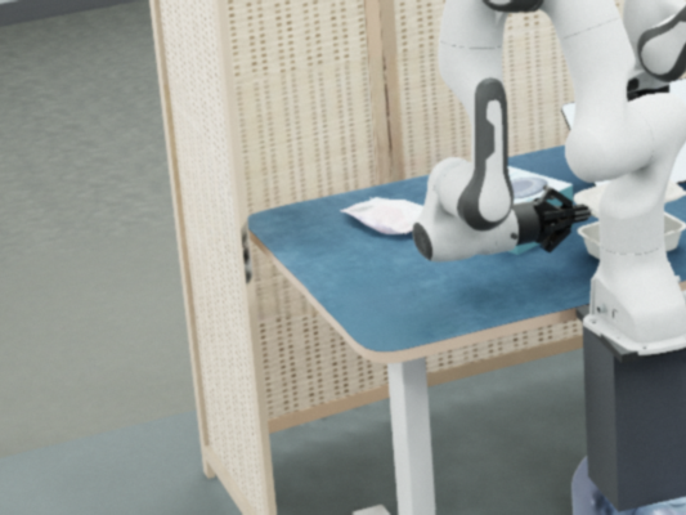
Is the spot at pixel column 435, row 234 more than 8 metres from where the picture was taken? No
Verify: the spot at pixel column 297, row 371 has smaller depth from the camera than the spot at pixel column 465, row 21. No
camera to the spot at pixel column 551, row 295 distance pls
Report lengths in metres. 4.23 metres
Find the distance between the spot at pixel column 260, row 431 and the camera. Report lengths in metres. 4.64 metres
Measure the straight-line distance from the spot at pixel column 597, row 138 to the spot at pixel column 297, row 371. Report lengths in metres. 1.52 metres
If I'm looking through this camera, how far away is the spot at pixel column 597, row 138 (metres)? 3.88 metres
